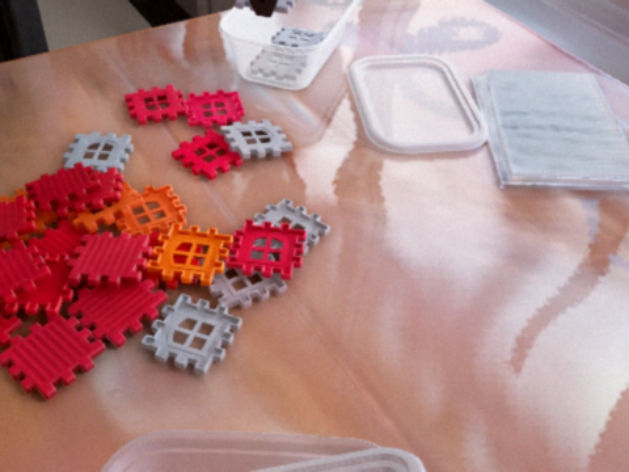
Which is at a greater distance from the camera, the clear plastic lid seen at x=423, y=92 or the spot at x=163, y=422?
The clear plastic lid seen at x=423, y=92.
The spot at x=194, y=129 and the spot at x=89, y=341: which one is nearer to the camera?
The spot at x=89, y=341.
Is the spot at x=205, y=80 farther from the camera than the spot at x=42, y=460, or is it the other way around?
The spot at x=205, y=80.
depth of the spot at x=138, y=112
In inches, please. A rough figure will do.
Around 25 inches.
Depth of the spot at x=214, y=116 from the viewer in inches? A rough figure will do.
Around 26 inches.
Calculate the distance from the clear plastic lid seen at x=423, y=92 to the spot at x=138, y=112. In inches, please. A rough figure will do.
Around 11 inches.
